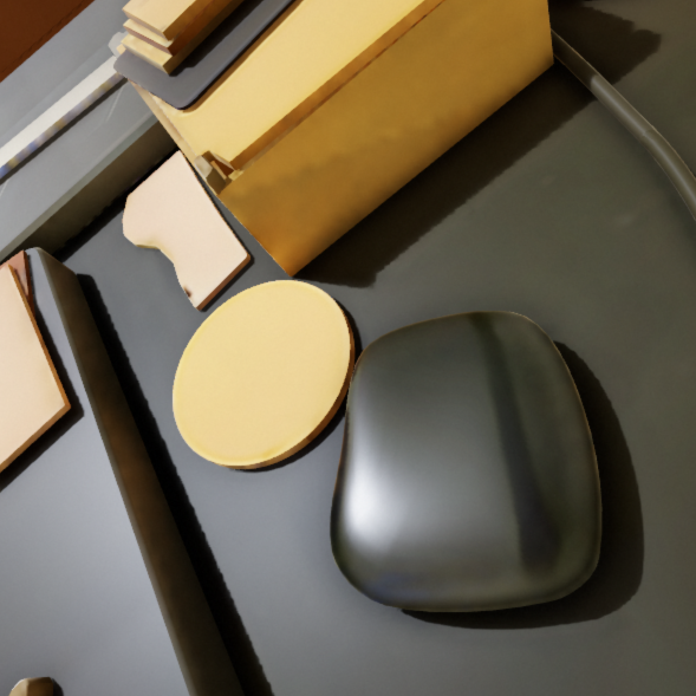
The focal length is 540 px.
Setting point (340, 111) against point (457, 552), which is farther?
point (340, 111)

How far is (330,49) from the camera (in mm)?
134

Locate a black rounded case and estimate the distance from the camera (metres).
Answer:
(477,469), 0.098 metres

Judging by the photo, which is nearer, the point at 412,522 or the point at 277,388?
the point at 412,522

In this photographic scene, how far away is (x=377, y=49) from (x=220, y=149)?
0.044 metres

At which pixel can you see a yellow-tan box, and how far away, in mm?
(459,47), 140 mm

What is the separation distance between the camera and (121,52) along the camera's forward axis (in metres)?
0.183

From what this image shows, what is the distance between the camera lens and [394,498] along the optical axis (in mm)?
101

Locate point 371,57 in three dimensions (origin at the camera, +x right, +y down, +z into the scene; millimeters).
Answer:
(5, -68, 130)

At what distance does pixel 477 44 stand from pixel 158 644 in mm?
158

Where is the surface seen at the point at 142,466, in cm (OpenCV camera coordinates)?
(-5.5, 3.2, 14.1)

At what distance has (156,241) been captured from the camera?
0.630ft

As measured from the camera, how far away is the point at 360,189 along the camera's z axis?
0.501ft

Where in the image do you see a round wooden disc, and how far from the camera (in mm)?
(244, 350), 150 mm

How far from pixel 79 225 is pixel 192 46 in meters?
0.094

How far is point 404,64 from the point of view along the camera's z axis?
0.135m

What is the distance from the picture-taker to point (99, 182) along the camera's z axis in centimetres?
21.0

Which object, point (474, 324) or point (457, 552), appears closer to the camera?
point (457, 552)

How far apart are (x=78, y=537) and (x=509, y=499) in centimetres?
9.9

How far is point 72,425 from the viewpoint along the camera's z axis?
0.468ft
